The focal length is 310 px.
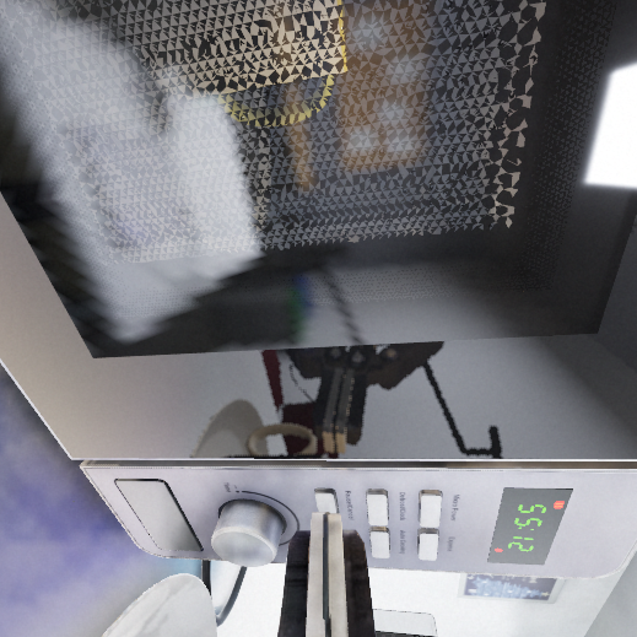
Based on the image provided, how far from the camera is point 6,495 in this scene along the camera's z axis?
0.128m

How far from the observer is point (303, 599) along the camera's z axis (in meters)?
0.083

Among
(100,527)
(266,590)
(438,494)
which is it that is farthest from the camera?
(266,590)

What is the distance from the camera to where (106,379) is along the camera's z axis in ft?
0.374

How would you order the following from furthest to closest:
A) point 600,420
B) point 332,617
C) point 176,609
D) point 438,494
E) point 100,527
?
point 176,609 > point 100,527 > point 438,494 > point 600,420 > point 332,617

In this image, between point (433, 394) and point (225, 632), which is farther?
point (225, 632)

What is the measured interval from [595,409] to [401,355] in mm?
65

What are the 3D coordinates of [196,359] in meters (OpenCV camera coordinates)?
(-0.041, 0.014, 0.105)

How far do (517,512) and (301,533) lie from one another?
89 millimetres

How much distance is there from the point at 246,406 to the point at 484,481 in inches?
3.77

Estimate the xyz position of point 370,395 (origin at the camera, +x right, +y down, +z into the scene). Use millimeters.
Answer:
(18, 26, 103)

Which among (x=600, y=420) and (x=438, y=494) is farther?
(x=438, y=494)

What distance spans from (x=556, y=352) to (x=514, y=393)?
0.058ft

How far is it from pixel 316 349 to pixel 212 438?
6.2cm

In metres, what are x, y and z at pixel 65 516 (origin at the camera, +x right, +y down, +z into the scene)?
(-0.122, 0.096, 0.151)

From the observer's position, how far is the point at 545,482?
11.3 centimetres

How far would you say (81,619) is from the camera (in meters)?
0.155

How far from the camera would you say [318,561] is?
8.9cm

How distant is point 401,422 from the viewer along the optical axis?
0.352 feet

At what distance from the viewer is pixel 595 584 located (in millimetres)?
688

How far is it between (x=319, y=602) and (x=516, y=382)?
0.272 ft

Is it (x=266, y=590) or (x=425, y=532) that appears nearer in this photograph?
(x=425, y=532)

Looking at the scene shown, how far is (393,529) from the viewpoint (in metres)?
0.138
